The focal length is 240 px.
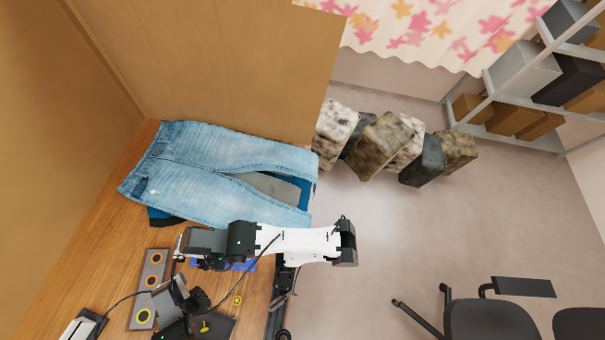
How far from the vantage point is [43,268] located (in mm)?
748

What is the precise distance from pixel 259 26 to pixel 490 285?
1519 millimetres

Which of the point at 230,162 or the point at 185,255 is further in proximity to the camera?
the point at 230,162

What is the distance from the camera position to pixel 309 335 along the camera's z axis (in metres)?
1.43

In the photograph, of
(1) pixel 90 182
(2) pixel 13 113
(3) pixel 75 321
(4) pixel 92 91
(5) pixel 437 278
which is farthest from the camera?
(5) pixel 437 278

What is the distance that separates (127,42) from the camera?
728 mm

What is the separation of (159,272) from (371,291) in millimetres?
1313

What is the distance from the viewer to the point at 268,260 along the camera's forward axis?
2.917ft

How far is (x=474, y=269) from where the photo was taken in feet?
5.76

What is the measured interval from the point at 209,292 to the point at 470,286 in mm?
1770

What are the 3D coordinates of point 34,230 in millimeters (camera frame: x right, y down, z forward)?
(-788, 177, 692)

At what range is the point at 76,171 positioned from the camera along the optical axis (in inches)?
30.88

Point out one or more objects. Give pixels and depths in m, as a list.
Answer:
- blue jeans [210,151]: 1.001 m
- blue cloth [302,203]: 0.994 m
- card stand [77,339]: 0.684 m

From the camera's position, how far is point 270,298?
83.6 cm

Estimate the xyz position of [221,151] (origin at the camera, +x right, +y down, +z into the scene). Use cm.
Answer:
(-34.6, -7.7, 100.9)

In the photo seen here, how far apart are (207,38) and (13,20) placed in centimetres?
41.9

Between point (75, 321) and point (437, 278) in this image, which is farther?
point (437, 278)

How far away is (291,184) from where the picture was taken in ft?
3.29
